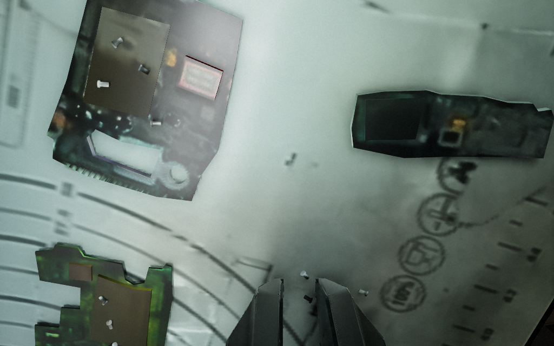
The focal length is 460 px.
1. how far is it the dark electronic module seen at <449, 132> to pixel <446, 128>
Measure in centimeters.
0.2 centimeters
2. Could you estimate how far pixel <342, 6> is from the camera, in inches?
5.8 inches
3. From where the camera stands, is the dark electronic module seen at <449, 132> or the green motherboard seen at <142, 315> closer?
the dark electronic module
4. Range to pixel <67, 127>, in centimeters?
15.7 centimeters
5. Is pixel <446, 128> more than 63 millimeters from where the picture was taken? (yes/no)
yes
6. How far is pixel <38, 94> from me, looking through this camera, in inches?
6.2 inches
